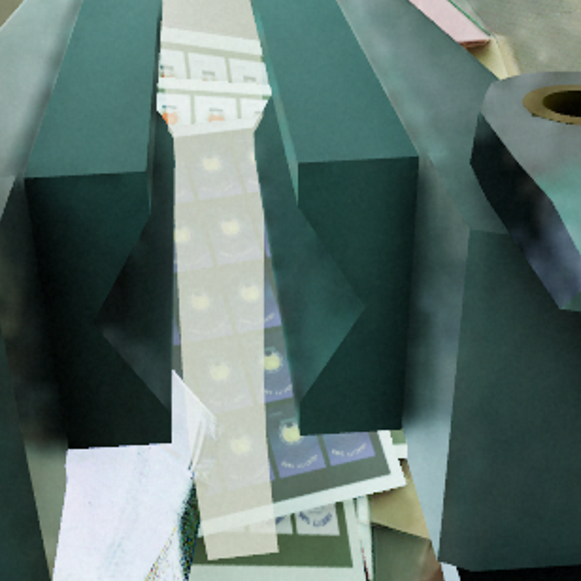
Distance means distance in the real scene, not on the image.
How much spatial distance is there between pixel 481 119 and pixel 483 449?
0.062 feet

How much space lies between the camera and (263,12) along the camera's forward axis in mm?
89

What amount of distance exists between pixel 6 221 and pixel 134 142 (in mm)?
13

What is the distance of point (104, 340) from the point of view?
0.213 feet

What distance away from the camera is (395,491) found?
111.4cm

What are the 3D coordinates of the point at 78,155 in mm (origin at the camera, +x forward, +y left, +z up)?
(61, 14, 9)

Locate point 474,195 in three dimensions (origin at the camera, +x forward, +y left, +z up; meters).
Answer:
(0.053, -0.010, 0.005)

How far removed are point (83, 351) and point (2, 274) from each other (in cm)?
1.5

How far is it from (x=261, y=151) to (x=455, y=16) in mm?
1336

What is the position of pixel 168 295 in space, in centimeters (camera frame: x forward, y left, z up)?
(8.2, 1.0, 0.0)

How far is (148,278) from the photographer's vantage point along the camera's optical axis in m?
0.079

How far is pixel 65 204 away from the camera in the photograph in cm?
5.9

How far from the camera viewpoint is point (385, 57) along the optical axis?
0.074 metres

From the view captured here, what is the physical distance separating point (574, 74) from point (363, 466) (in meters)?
1.055

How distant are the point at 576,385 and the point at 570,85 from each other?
1.6cm

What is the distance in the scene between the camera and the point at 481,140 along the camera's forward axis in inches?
2.01

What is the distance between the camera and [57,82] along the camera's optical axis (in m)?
0.074

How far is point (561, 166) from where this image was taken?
0.045m
